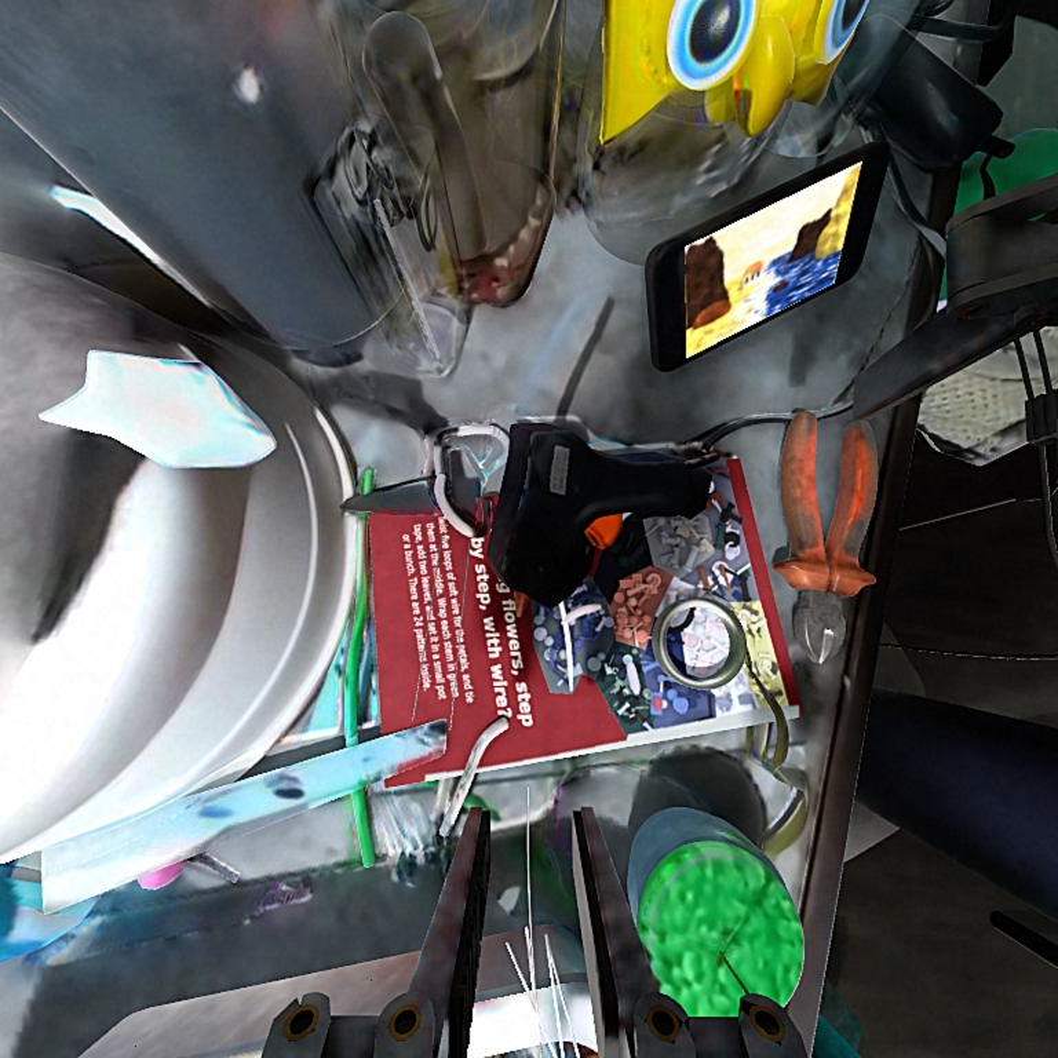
<question>I need the length of the black phone. (Unit: cm)</question>
<answer>17.0 cm.</answer>
